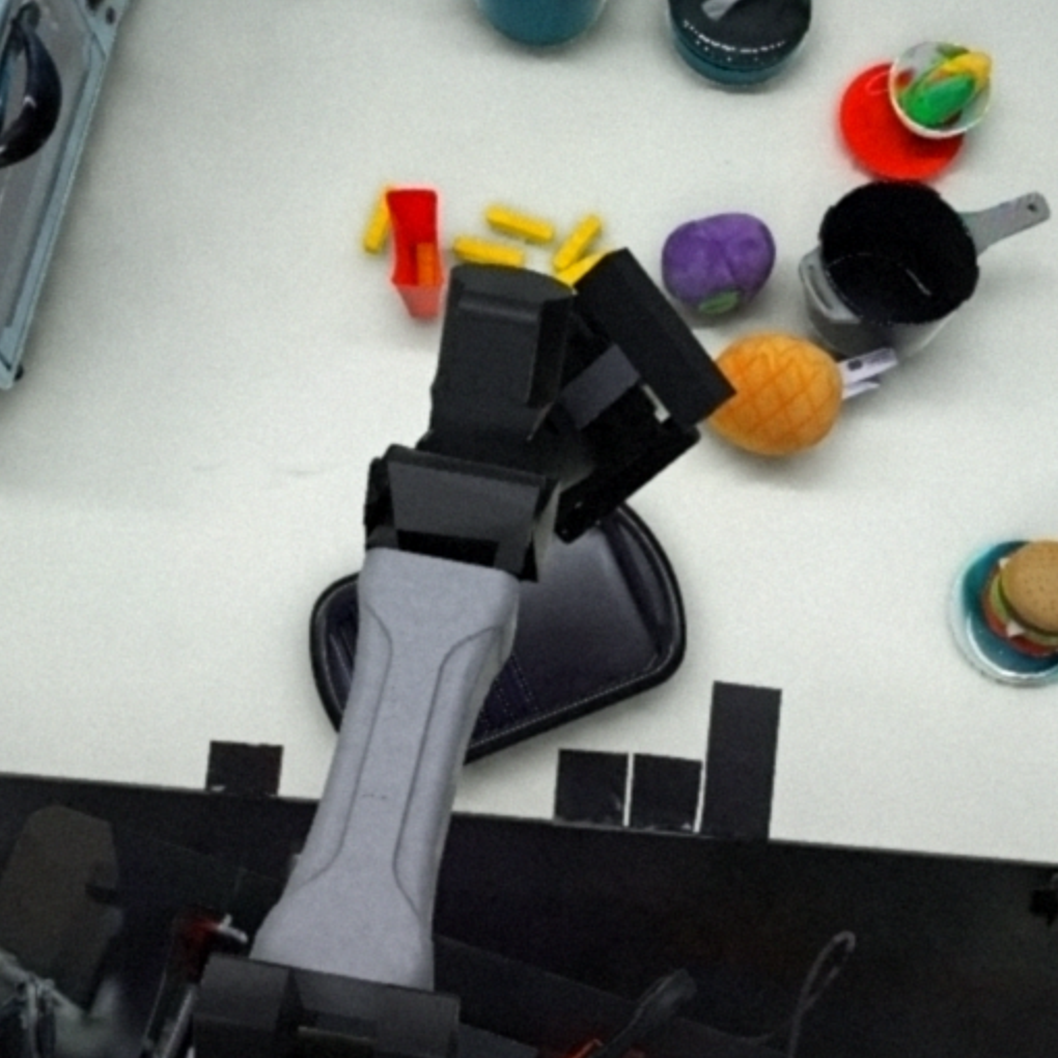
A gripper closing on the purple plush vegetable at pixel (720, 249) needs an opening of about 8 cm.
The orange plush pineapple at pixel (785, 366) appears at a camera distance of 108 cm.
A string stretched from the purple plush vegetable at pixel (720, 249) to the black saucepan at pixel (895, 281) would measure 15 cm.
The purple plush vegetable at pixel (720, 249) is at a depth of 112 cm.
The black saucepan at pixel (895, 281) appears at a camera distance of 119 cm.
